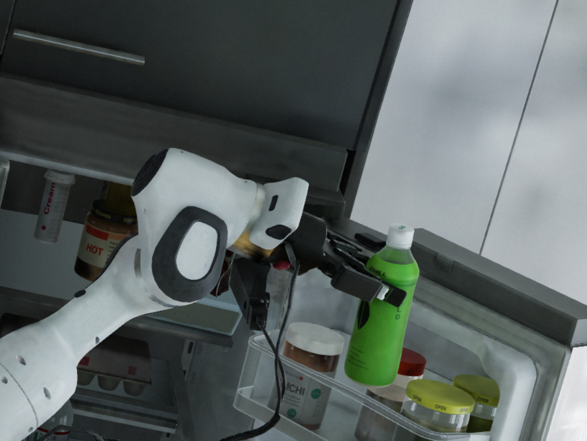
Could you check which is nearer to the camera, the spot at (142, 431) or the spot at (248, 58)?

The spot at (248, 58)

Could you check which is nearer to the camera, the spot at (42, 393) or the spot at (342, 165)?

The spot at (42, 393)

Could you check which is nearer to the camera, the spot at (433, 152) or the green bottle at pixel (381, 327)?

The green bottle at pixel (381, 327)

